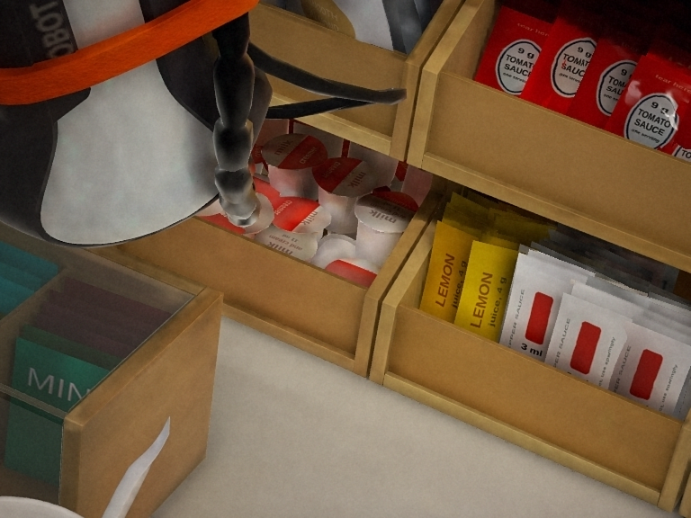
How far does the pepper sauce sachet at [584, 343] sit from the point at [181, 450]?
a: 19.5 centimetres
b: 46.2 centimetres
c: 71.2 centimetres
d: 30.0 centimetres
a
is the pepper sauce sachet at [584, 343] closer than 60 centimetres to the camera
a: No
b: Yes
a
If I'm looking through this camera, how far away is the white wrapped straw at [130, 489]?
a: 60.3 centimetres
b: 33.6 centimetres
a
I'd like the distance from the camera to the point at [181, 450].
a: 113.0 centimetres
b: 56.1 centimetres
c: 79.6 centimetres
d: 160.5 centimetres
c
